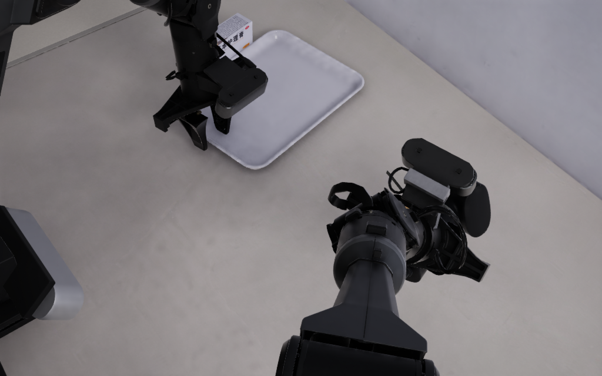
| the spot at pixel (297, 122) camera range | 127.4 cm |
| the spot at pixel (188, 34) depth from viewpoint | 107.1 cm |
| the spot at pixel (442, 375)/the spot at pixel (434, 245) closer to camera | the spot at pixel (434, 245) |
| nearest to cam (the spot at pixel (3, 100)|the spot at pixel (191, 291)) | the spot at pixel (191, 291) |
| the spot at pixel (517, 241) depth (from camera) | 115.1 cm |
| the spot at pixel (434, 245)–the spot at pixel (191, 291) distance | 35.2 cm |
